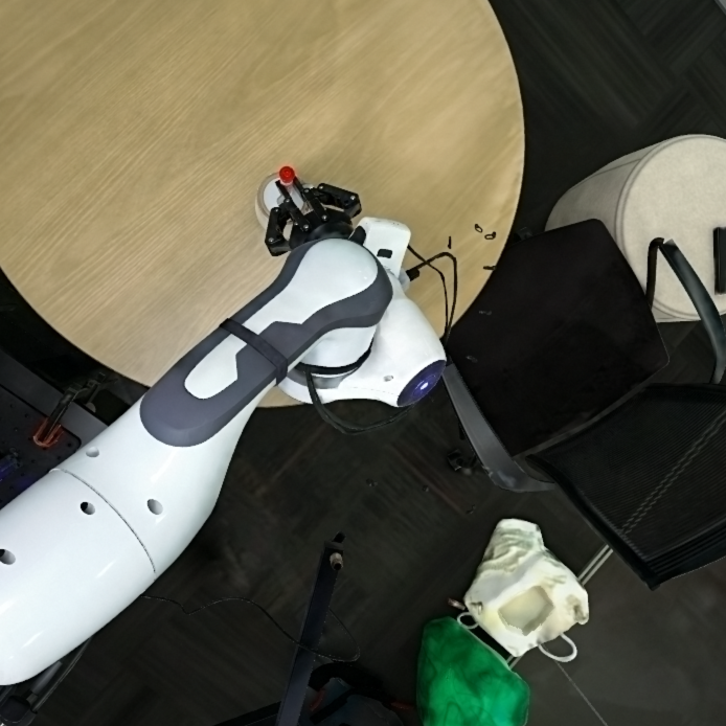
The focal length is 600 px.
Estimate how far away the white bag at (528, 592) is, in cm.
169.7
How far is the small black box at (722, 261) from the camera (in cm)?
146.5
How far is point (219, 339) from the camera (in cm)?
46.6
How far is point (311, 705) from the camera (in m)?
1.731
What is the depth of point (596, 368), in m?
1.425
